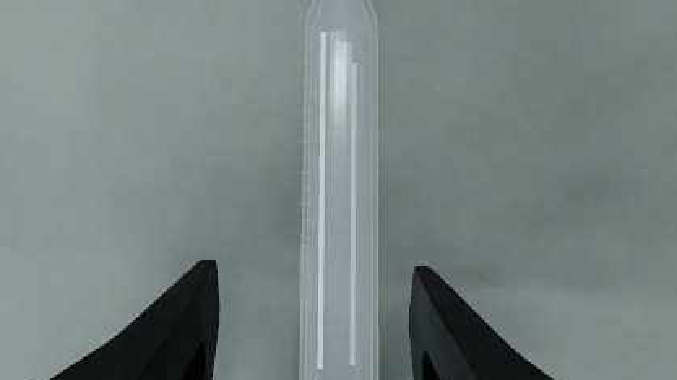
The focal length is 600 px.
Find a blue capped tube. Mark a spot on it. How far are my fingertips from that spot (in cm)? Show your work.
Where the fingertips would meet: pixel (313, 288), depth ≈ 11.5 cm
Blue capped tube: pixel (336, 262), depth ≈ 11.6 cm
Forward = object depth − fingertip depth = 11.6 − 11.5 = 0.1 cm
Right of the fingertips ≈ 0.4 cm
Down from the fingertips ≈ -0.5 cm
Straight-line distance = √(forward² + right² + down²) = √(0.1² + 0.4² + (-0.5)²) = 0.6 cm
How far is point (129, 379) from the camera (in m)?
0.070
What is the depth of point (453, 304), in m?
0.092
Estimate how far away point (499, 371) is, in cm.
7.2
